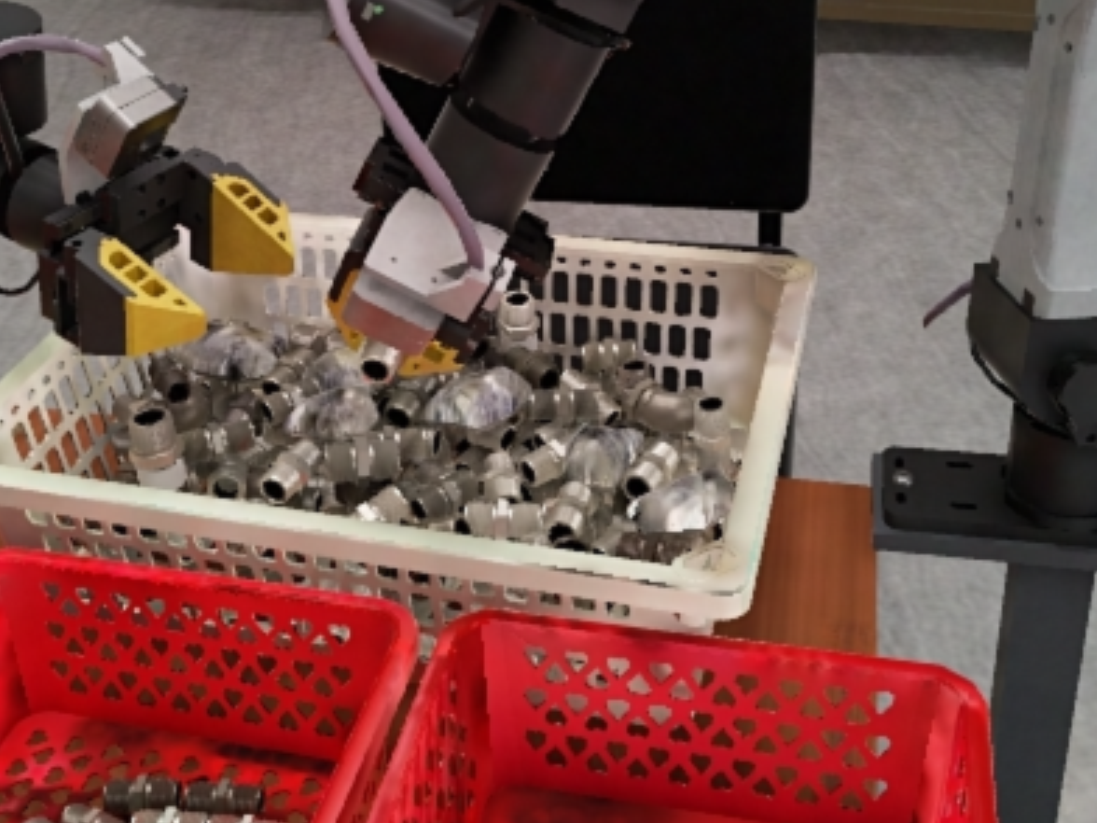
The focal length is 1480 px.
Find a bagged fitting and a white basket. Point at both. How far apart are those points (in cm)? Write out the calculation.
Bagged fitting: at (460, 404), depth ≈ 89.5 cm
White basket: at (768, 379), depth ≈ 80.7 cm
Gap across the image ≈ 17.1 cm
Depth gap = 89.5 − 80.7 = 8.8 cm
Total distance = √(gap across the image² + depth gap²) = √(17.1² + 8.8²) = 19.2 cm
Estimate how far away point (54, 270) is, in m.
0.762
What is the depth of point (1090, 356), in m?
0.769
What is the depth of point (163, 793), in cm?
70.6
